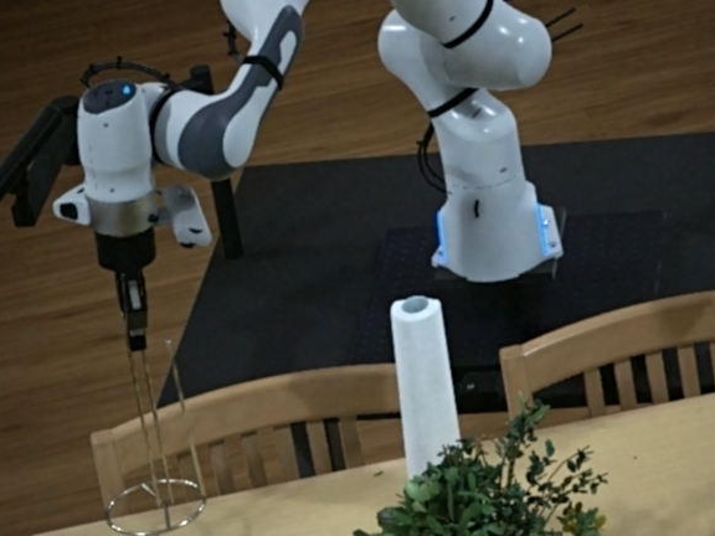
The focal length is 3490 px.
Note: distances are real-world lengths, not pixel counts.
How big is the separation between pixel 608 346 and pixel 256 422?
490 millimetres

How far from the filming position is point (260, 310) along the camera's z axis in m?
5.213

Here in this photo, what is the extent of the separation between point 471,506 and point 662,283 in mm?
1007

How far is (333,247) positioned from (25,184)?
702mm

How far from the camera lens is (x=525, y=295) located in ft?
16.632

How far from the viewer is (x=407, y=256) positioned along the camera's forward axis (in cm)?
523.8

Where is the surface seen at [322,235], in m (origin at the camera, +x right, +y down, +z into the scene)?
(-0.055, -0.051, 5.408)

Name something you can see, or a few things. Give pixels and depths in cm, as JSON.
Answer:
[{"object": "paper towel holder", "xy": [168, 344], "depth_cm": 443.8}, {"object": "potted green plant", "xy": [452, 482], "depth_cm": 418.4}]

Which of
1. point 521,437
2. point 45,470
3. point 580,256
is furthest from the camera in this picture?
point 45,470

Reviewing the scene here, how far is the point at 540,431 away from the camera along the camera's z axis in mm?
4714

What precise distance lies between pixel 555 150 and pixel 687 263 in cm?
47.7

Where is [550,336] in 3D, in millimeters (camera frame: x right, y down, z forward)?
(261, 93, 4724)

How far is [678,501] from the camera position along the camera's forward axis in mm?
4500

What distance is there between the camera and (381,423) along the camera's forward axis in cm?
629.1

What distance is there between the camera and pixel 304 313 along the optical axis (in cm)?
518.5

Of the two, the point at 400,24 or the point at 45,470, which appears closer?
the point at 400,24

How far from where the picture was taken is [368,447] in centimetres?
622.3

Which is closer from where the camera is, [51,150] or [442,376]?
[442,376]
